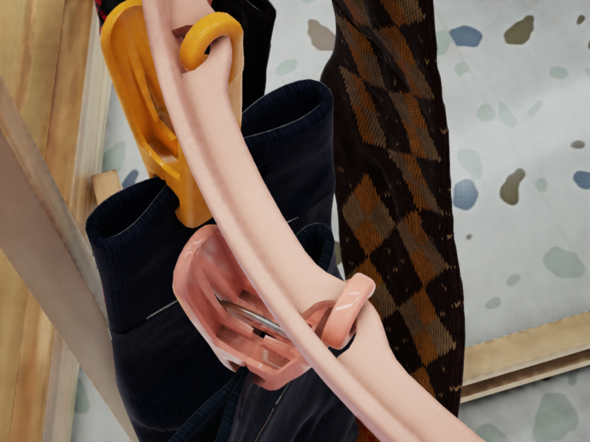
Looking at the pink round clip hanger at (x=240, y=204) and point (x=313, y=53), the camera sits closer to the pink round clip hanger at (x=240, y=204).
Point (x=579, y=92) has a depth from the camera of 26.7 inches.
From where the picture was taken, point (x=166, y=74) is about 10.2 inches away.
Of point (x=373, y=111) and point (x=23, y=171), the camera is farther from point (x=373, y=111).
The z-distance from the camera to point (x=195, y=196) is 12.5 inches.
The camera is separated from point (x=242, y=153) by 10.1 inches.
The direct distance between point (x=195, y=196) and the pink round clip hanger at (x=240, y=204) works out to 2.6 inches.
